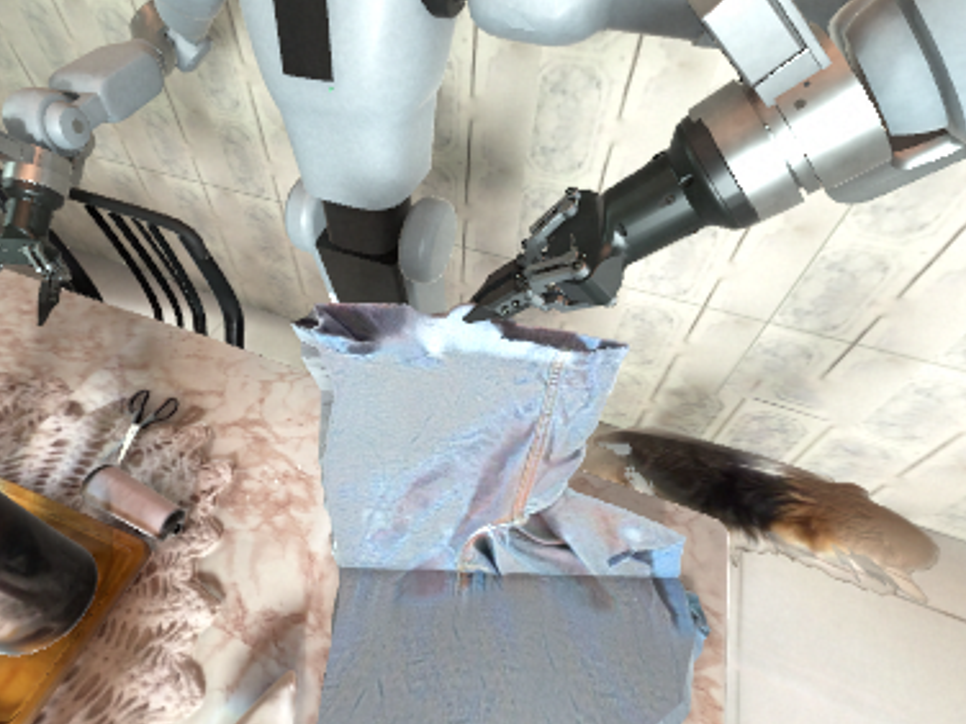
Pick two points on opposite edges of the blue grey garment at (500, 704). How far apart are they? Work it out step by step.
True size ≈ 35.8 cm
Edges: (321, 692), (684, 718)
Apparent size = √((684 − 321)² + (718 − 692)²) = 364 px
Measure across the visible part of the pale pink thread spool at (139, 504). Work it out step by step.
True size ≈ 13.6 cm
Edges: (87, 477), (182, 527)
Apparent size = √((182 − 87)² + (527 − 477)²) = 107 px
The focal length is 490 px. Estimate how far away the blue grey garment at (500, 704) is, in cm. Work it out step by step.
Depth = focal length × true size / apparent size = 490 × 35.8 / 364 = 48.2 cm
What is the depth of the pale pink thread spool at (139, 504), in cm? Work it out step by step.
Depth = focal length × true size / apparent size = 490 × 13.6 / 107 = 62.3 cm
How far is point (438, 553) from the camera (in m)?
0.558
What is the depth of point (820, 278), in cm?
100.2
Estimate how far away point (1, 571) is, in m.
0.431
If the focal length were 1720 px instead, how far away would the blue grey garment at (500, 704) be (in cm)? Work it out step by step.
Depth = focal length × true size / apparent size = 1720 × 35.8 / 364 = 169.2 cm
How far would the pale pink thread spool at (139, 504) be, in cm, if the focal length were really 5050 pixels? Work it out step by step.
Depth = focal length × true size / apparent size = 5050 × 13.6 / 107 = 641.9 cm
